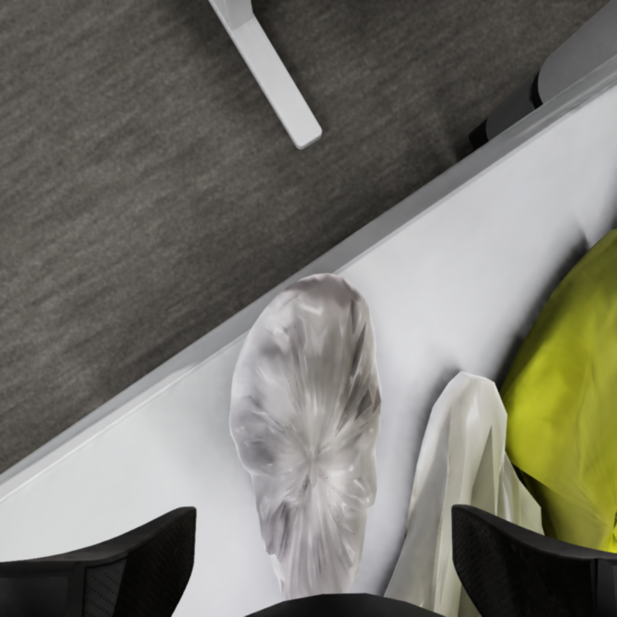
- Is pixel column 69, row 214 more than 120 cm from where the picture was taken? Write 1 for yes and 0 for no.
- 0
- how much further back is pixel column 490, row 340 compared to pixel column 1, row 595
- 17.4 cm
- How far is pixel column 211, row 53 from me, looking through this camera?
- 75.3 cm
- Depth estimate for pixel column 483, row 537, please.
- 11.2 cm
- What distance separates pixel column 160, row 416 from the camera?
- 23.6 cm
- Where along the depth axis is pixel column 214, row 138, counting from the camera?
- 76.5 cm
